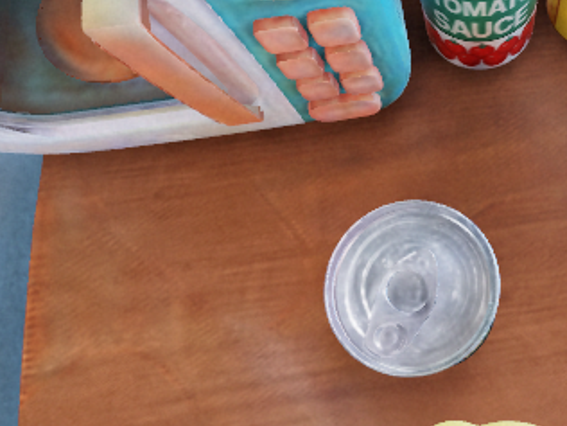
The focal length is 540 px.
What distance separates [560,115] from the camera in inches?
10.85

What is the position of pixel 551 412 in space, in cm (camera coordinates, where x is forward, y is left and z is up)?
(24.2, -13.6, -10.2)

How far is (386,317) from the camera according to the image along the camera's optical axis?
0.21 metres

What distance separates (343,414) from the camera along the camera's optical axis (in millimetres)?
282

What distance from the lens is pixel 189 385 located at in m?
0.32

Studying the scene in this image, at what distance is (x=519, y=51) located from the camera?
28.9 centimetres

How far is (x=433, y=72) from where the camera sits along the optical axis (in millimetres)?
311

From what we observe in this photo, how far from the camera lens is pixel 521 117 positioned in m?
0.28

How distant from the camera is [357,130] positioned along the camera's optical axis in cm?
31.9

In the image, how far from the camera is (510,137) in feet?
0.93
